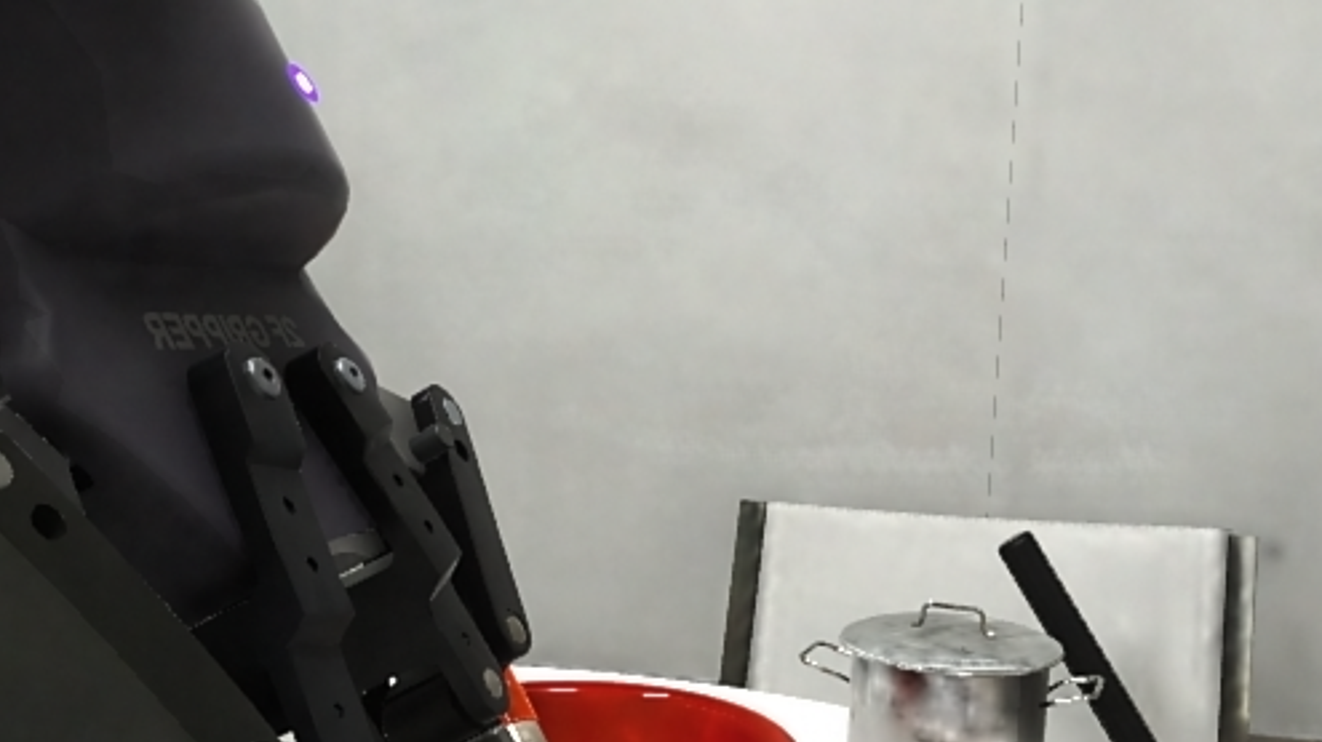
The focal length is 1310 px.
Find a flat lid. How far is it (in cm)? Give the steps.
Location: (1010, 652)
Opposite edges: (846, 625), (1062, 652)
Span in pixels = √((1062 − 846)² + (652 − 625)²) = 218 px
Physical span ≈ 9.8 cm
Depth = focal length × physical span ÷ span in pixels = 1310 × 9.8 ÷ 218 = 58.9 cm
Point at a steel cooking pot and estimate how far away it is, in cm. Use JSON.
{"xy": [906, 719], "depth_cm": 54.9}
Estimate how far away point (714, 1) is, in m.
1.22
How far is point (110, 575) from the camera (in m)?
0.15
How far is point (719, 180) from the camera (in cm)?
124.0
